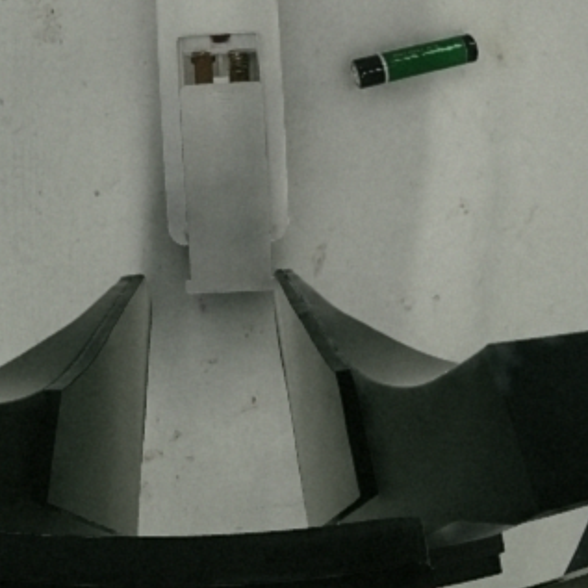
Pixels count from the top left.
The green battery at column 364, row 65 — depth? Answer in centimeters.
about 16.4 cm
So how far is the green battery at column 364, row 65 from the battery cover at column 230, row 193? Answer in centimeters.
about 5.9 cm
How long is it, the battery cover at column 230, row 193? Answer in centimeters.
about 6.3 cm
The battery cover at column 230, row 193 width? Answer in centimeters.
about 2.3 cm
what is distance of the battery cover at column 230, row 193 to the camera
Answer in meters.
about 0.160 m
